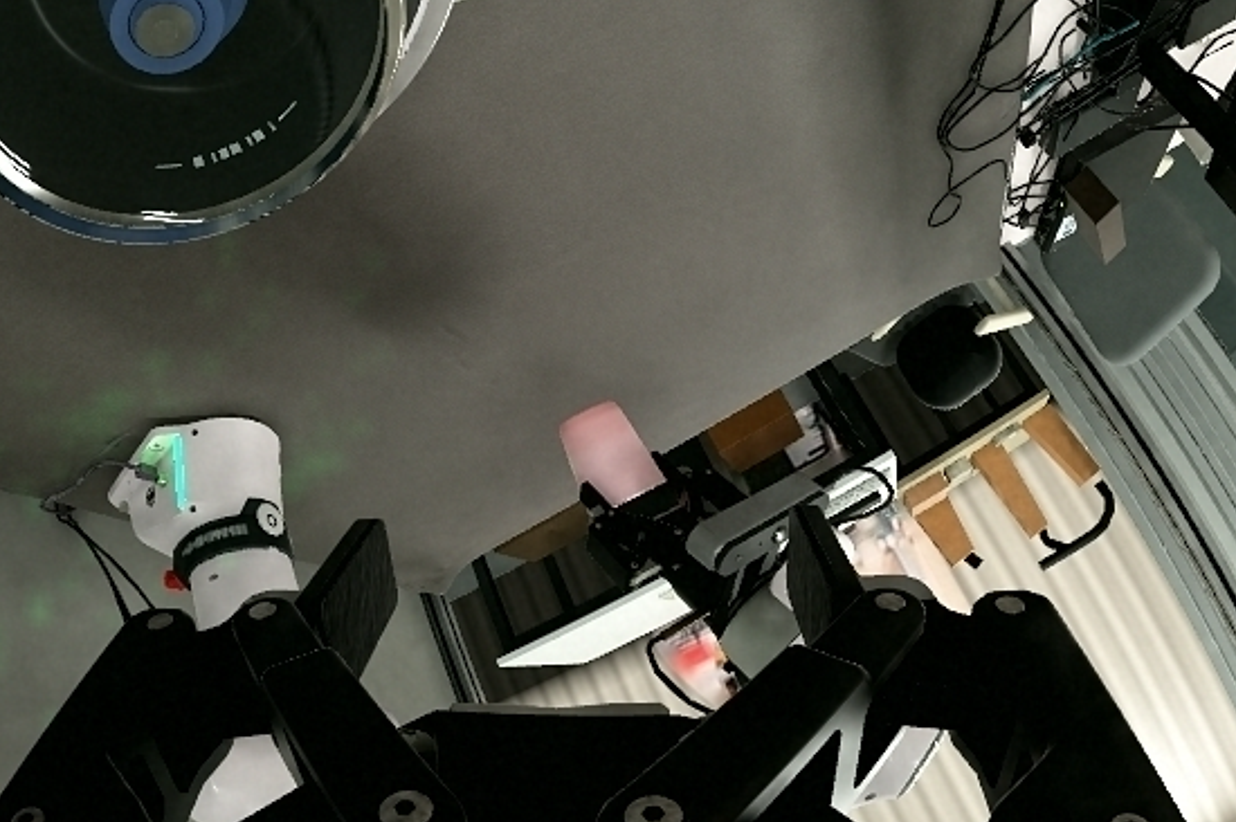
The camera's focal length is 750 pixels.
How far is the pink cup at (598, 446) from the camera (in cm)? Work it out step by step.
Real size ≈ 8.7 cm
Edges: (578, 413), (631, 498)
Apparent size = √((631 − 578)² + (498 − 413)²) = 100 px
Depth = focal length × real size / apparent size = 750 × 8.7 / 100 = 65.2 cm
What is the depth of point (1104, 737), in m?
0.073
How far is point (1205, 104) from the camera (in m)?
0.693
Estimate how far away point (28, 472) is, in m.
0.577
